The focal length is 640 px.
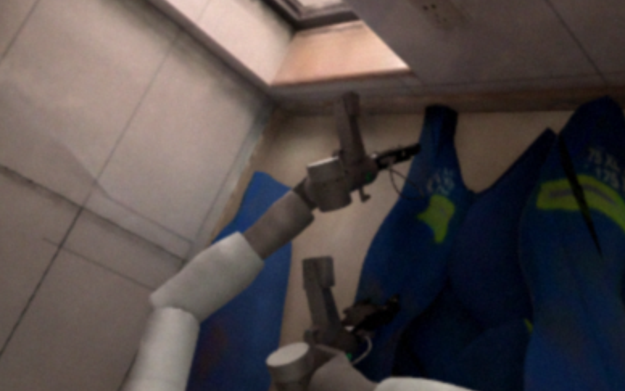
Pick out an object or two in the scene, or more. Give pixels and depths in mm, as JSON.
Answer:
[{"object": "wall socket", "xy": [437, 8], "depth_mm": 1030}]

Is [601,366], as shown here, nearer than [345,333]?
Yes

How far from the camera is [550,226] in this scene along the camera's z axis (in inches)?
36.81

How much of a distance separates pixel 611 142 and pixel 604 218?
0.128 meters

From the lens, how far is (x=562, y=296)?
0.880 meters

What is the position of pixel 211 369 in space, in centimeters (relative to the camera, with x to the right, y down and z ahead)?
(-21.8, 37.6, 137.9)

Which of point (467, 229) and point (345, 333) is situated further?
point (467, 229)

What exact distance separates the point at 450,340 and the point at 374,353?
0.425 ft

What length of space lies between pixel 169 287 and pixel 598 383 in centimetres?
63.6

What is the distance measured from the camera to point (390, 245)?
1.196 m

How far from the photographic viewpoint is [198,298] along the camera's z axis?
3.333 feet

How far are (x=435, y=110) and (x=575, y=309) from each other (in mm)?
574

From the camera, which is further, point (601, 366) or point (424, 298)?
point (424, 298)

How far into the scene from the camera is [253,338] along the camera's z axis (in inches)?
53.10

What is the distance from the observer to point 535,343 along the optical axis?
0.871 m

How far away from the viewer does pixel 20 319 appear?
1.393 meters

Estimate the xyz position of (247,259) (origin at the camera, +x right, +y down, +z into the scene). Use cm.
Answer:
(-10.6, 10.4, 103.1)

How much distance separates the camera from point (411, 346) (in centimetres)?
110.2
